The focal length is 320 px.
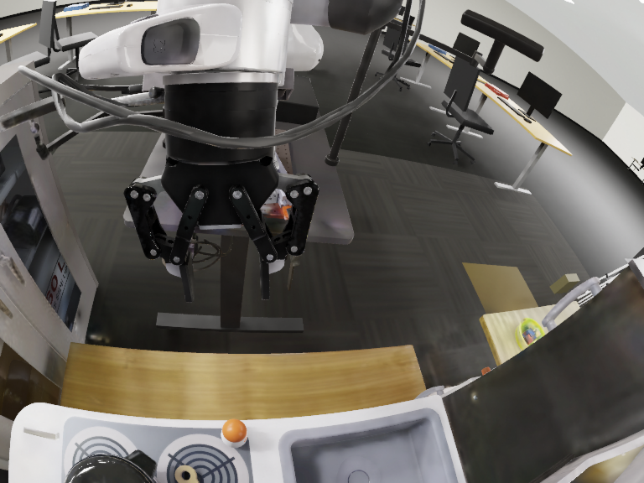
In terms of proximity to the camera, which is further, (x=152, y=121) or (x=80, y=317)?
(x=80, y=317)

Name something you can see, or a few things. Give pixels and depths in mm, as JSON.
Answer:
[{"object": "door", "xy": [579, 289], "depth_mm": 283}]

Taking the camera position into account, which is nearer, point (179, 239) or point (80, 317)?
point (179, 239)

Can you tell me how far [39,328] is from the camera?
71.3 cm

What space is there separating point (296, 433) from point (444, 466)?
23.4 centimetres

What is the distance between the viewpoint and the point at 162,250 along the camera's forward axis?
22.4cm

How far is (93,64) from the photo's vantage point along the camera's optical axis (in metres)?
0.109

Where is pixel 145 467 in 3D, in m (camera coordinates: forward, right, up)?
(0.249, -0.191, -0.244)

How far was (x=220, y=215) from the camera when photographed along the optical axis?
0.217 meters

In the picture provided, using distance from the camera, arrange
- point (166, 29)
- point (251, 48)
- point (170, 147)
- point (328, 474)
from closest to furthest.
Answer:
point (166, 29), point (251, 48), point (170, 147), point (328, 474)

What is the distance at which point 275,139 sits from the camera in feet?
0.491

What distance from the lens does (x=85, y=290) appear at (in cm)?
111.7

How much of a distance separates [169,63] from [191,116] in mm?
44

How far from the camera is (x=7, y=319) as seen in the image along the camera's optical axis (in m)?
0.540

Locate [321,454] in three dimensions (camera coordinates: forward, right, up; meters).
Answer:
(0.419, -0.001, -0.327)

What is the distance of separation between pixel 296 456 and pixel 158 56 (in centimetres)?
50.3

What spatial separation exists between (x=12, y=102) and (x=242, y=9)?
870 mm

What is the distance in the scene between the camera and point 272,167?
0.212 m
